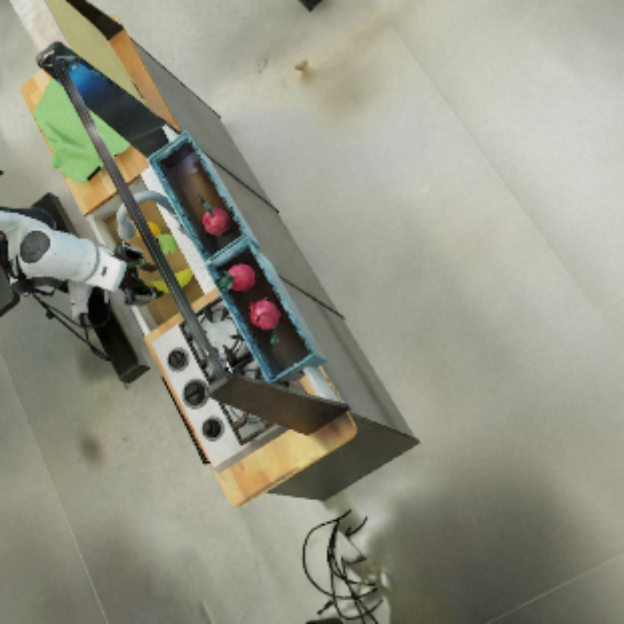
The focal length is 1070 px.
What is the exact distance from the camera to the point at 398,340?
263.5 centimetres

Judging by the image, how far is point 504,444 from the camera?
8.244 ft

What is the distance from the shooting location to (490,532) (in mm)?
2486

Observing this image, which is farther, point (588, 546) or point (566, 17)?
point (566, 17)

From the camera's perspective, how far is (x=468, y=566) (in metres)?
2.486

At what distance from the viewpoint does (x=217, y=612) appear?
264.3 cm

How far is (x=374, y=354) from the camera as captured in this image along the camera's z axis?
264.7 cm

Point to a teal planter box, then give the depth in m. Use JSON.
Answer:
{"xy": [185, 175], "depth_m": 2.128}

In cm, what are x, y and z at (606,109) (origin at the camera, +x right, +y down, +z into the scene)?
(67.0, -47.3, 258.7)

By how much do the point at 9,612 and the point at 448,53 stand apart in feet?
6.075

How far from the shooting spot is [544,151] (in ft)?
8.574

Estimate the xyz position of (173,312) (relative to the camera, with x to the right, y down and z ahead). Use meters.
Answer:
(-0.298, -0.001, 2.287)

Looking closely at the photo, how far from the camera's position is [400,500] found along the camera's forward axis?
2.560 m

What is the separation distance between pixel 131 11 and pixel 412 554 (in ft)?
5.620

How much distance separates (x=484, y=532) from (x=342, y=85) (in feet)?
3.806

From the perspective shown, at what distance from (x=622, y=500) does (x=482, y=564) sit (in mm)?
324
